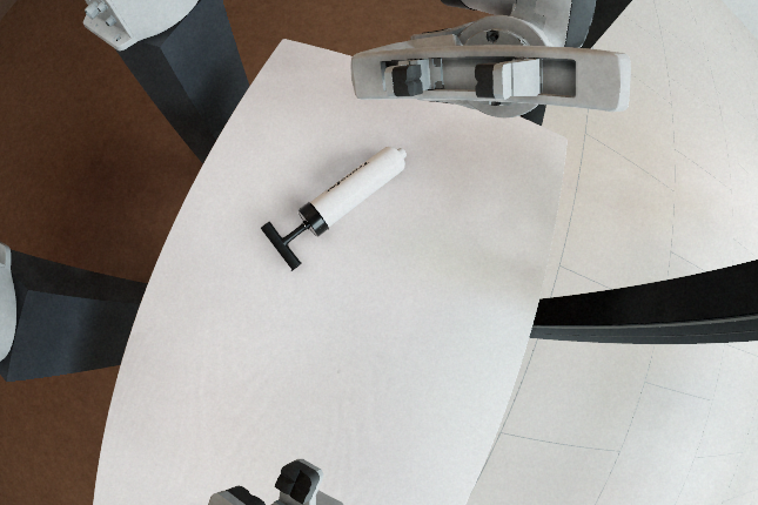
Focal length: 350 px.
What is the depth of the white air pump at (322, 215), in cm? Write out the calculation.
Actual size ≈ 17.8 cm
Endpoints: (276, 249), (405, 157)
Size in the image = √((405 − 276)² + (249 − 157)²) = 158 px
Depth = focal length × actual size ÷ size in the image = 350 × 17.8 ÷ 158 = 39.4 cm
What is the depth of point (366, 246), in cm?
40.2
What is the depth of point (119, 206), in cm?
108.7
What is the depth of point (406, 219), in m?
0.417
